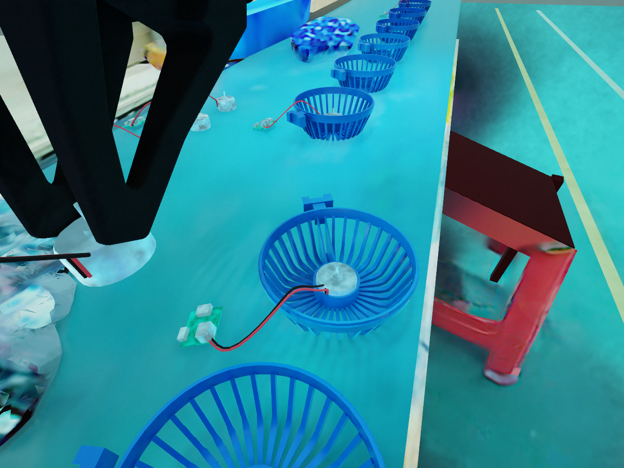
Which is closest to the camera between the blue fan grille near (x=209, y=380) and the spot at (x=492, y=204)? The blue fan grille near (x=209, y=380)
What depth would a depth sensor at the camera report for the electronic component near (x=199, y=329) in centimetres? Roughly 16.7 cm
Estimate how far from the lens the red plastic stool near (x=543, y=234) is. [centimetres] Roughly 63.4 cm
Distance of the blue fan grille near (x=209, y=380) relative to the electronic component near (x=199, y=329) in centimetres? Roughly 5.1 cm
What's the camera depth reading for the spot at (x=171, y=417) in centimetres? Roughly 11.6 cm
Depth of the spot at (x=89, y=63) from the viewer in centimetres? Roughly 6.5 cm
